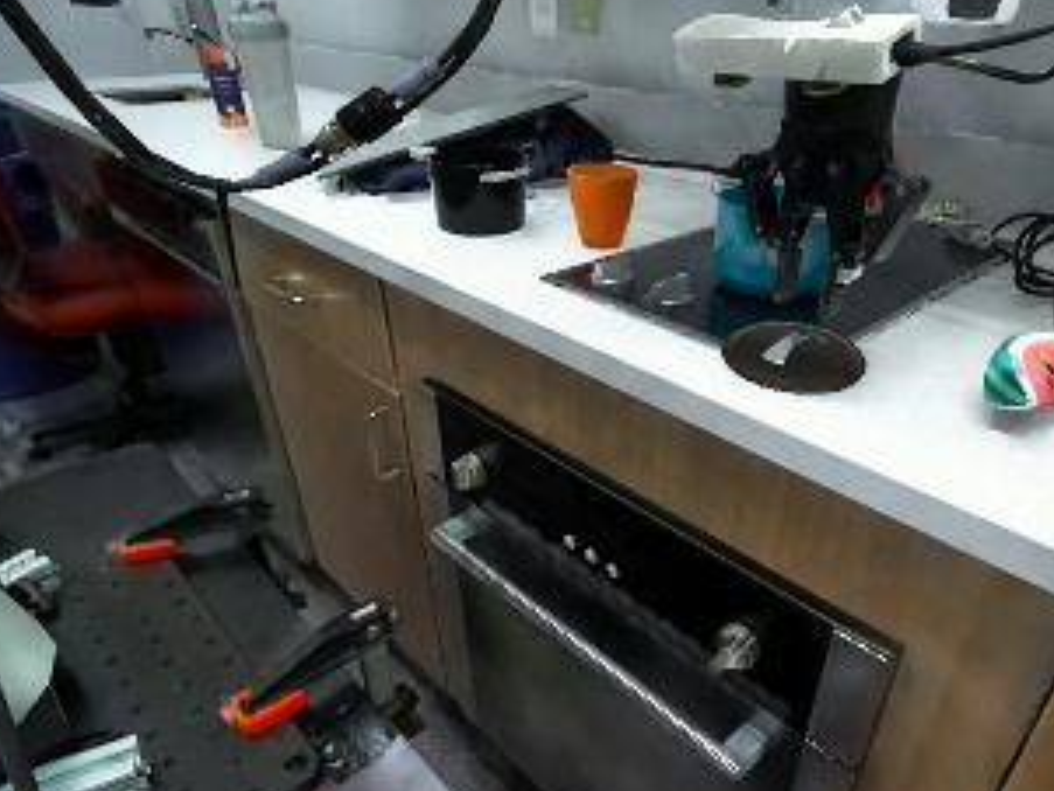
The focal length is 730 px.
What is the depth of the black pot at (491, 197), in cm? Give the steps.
Physical size ≈ 10.4 cm
Edge pixels: (431, 192), (524, 192)
Size in the image = 524 - 431 = 93 px
Distance = focal length × physical size / size in the image = 730 × 10.4 / 93 = 81.6 cm
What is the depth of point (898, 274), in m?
0.743
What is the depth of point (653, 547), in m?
0.634
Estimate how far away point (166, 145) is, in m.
1.273
